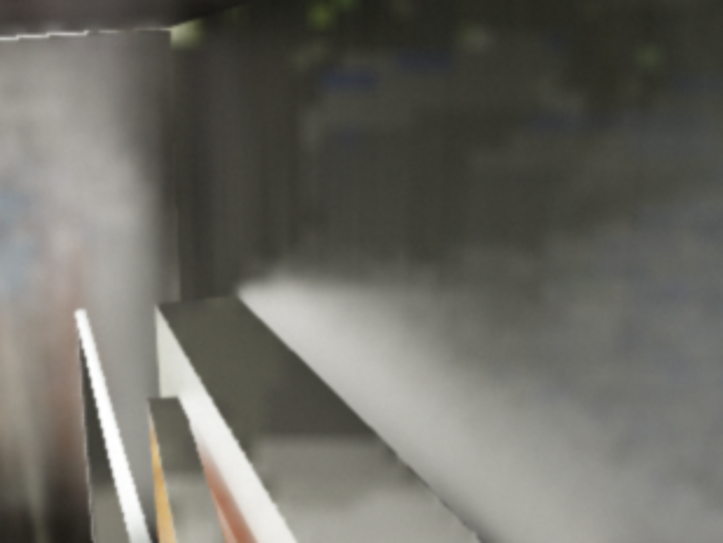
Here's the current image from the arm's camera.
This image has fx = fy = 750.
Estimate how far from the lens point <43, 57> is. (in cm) ~31.9 centimetres
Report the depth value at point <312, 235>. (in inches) ~7.9 inches
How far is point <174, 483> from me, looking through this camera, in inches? ~7.2 inches
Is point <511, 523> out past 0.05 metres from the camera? yep
